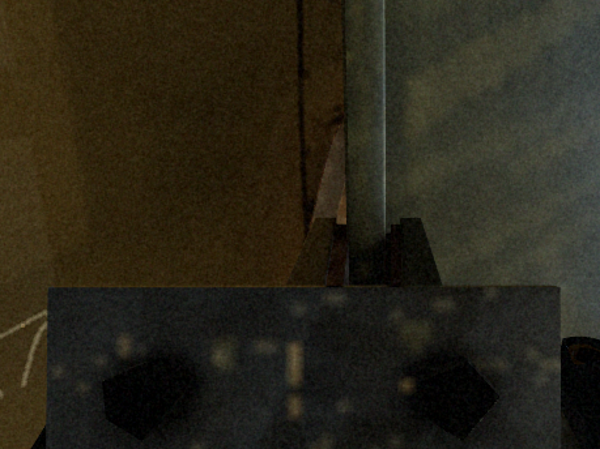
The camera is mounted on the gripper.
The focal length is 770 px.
**Next: depth of the surface at x=548, y=31 minus depth of the surface at x=543, y=341. [cm] Round it. Leave out the unit.**
17

**Say whether the surface at x=229, y=106 is located less than 10 centimetres from the camera that shot this. Reply YES or NO.**
NO.

**what depth is the surface at x=374, y=223 at
[cm] Round it. Leave out the unit.**
15

